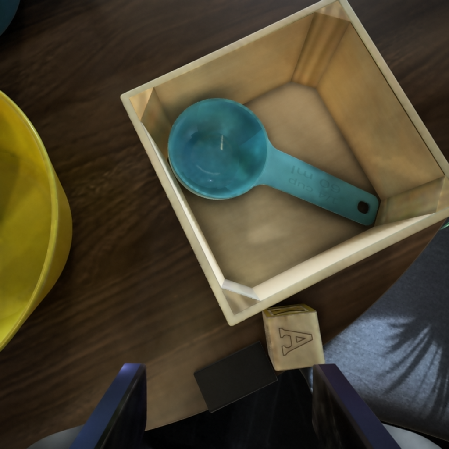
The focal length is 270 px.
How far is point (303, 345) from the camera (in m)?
0.16
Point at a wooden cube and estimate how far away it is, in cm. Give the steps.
Position in the image: (285, 351)
Opposite edges: (288, 305), (298, 368)
Span in pixels = sqrt((298 - 288)**2 + (368 - 305)**2) = 64 px
Actual span ~ 3.9 cm
Distance = focal length * actual span / span in pixels = 270 * 3.9 / 64 = 16.5 cm
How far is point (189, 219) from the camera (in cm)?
13.8
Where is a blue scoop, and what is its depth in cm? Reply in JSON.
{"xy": [220, 133], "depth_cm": 19.1}
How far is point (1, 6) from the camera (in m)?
0.20
